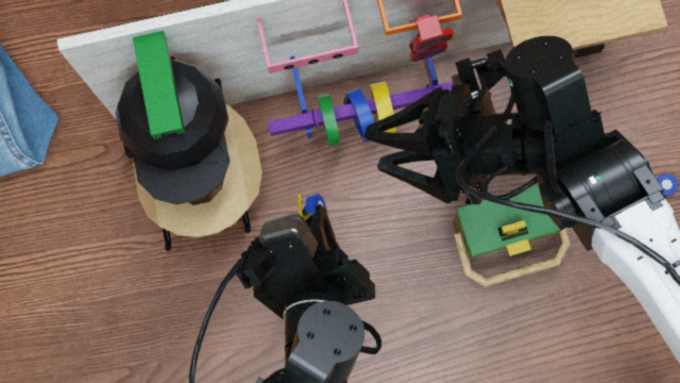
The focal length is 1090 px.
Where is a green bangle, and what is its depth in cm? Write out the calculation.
Pixel: (330, 113)
Edge pixels: (323, 94), (335, 146)
Size in the image = √((335 - 323)² + (146 - 94)²) = 53 px
Actual size ≈ 6.1 cm
Distance = focal length × actual size / size in the image = 1090 × 6.1 / 53 = 125.5 cm
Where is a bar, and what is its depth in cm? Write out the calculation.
Pixel: (296, 121)
Edge pixels: (268, 130), (322, 117)
Size in the image = √((322 - 268)² + (130 - 117)²) = 56 px
Actual size ≈ 6.3 cm
Distance = focal length × actual size / size in the image = 1090 × 6.3 / 56 = 122.6 cm
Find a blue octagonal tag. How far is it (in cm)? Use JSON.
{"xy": [311, 204], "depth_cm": 107.9}
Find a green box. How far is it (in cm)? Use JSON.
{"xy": [514, 233], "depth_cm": 125.5}
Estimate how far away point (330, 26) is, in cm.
119.7
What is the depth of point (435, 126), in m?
0.984
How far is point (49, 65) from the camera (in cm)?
139.9
